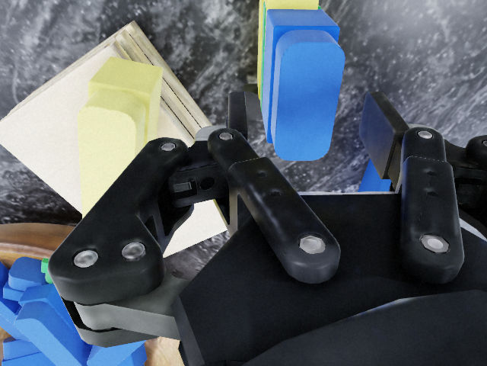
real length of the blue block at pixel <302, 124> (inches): 3.1
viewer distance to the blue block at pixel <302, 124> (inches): 7.1
